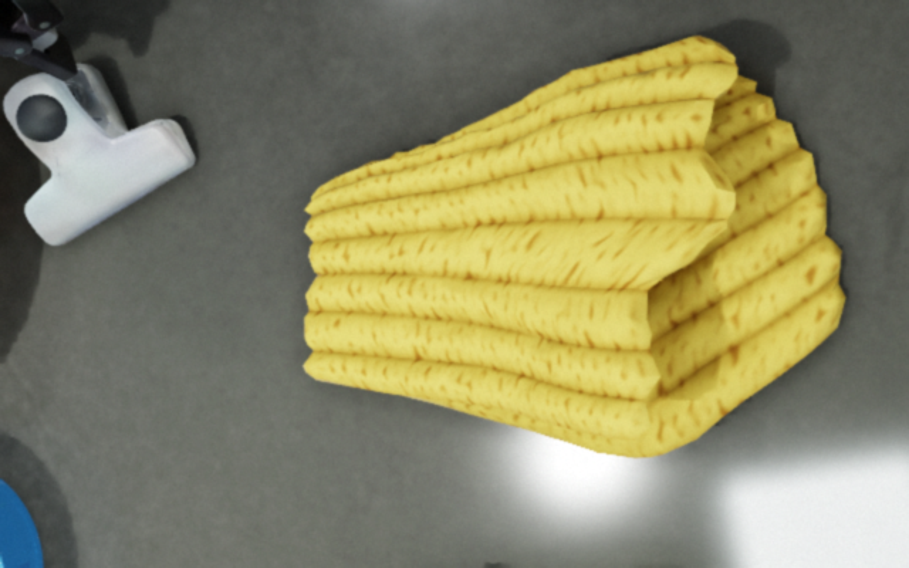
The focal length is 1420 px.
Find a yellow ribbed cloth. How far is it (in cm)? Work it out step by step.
Pixel: (588, 240)
Edge pixels: (345, 385), (815, 173)
Size in the image = sqrt((815 - 345)**2 + (385 - 173)**2) = 516 px
Physical size ~ 20.7 cm
Distance from the camera = focal length * physical size / size in the image = 1420 * 20.7 / 516 = 57.0 cm
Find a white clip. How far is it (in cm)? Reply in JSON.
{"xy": [68, 144], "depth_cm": 63.7}
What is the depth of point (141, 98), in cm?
65.6
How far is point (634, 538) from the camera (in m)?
0.585
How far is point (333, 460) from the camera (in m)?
0.632
